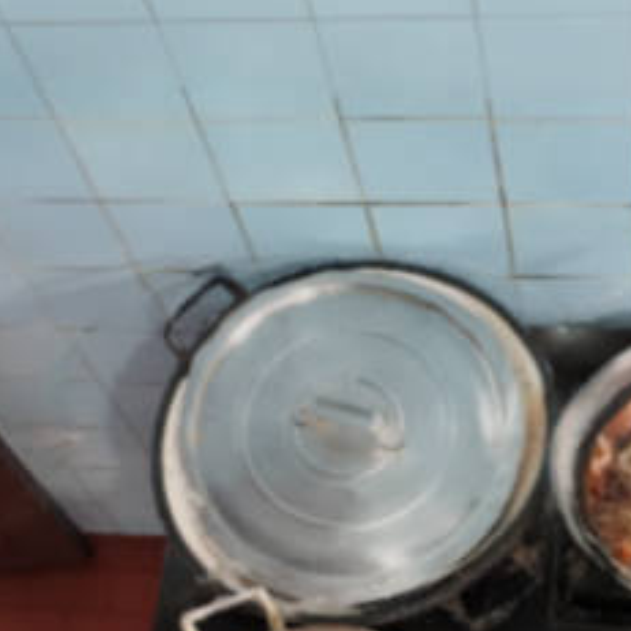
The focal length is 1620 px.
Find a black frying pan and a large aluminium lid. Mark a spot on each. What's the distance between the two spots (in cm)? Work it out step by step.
Black frying pan: at (621, 460), depth: about 167.4 cm
Large aluminium lid: at (397, 411), depth: about 176.9 cm
Difference in the image plane: about 23.6 cm
Depth difference = 176.9 - 167.4 = 9.5 cm
Total distance = sqrt(difference in the image plane^2 + depth difference^2) = sqrt(23.6^2 + 9.5^2) = 25.4 cm
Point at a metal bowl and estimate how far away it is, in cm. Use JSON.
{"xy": [605, 389], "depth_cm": 172.3}
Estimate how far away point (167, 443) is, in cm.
179.1
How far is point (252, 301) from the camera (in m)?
1.839
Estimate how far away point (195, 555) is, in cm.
173.3
